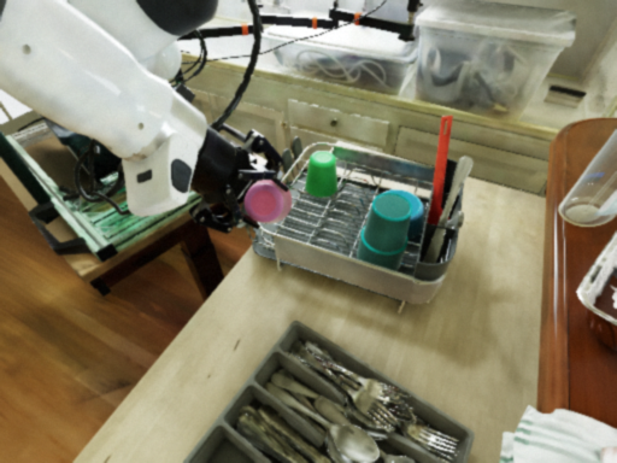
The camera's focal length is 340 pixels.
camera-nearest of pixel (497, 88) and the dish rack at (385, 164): The dish rack at (385, 164).
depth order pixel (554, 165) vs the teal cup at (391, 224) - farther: Pixel (554, 165).
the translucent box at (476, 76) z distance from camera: 107.4 cm.
